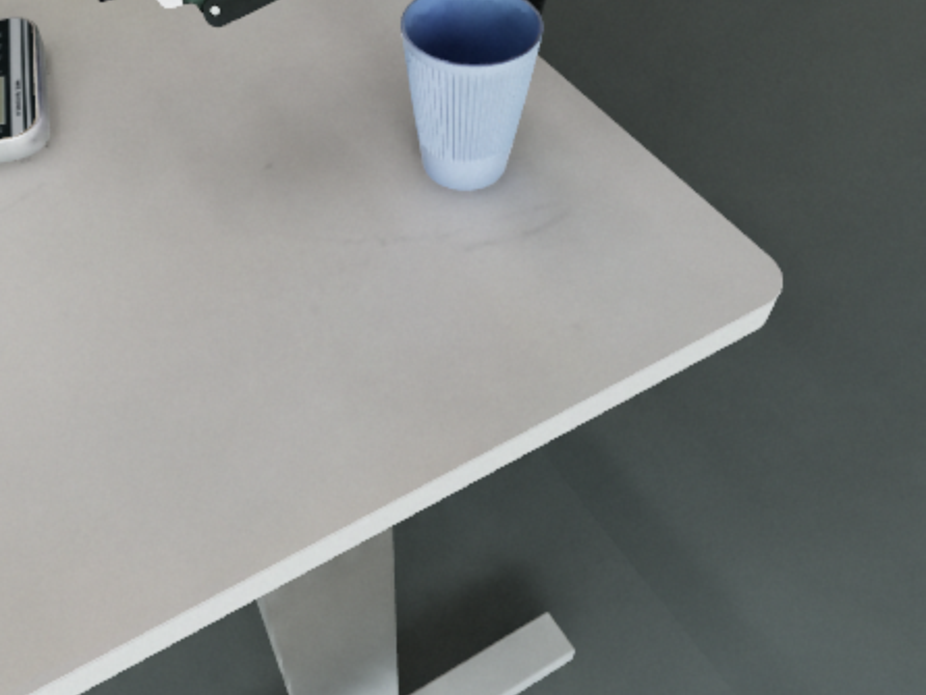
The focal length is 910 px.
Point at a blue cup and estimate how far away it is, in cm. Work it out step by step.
Location: (478, 88)
Edge pixels: (407, 71), (524, 100)
Size in pixels = sqrt((524 - 407)^2 + (100 - 71)^2) = 121 px
Physical size ≈ 7.2 cm
Depth = focal length * physical size / size in pixels = 910 * 7.2 / 121 = 54.1 cm
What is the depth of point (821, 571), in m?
1.221
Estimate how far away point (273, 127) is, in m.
0.636
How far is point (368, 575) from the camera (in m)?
0.656
